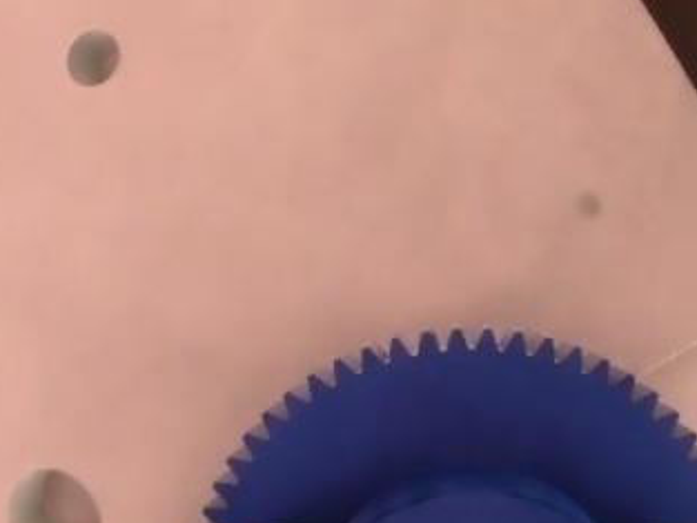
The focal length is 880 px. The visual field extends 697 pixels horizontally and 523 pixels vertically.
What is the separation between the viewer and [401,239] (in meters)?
0.126

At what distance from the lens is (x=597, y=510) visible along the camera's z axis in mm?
88

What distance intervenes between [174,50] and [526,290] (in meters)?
0.064

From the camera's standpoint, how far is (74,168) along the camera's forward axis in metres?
0.132

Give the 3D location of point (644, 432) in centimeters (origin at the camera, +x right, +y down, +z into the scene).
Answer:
(3.1, 1.8, 8.8)

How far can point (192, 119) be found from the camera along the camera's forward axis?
0.130 m

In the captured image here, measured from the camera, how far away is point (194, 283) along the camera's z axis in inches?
5.10

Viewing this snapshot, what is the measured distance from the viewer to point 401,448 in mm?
91

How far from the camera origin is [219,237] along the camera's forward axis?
0.424 feet

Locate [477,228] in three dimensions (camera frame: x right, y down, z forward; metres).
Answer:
(0.018, -0.005, 0.124)

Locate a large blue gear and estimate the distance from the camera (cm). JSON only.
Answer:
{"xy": [457, 484], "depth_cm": 8.2}

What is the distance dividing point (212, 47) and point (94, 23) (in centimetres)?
2.0

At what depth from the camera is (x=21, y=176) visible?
0.134 m
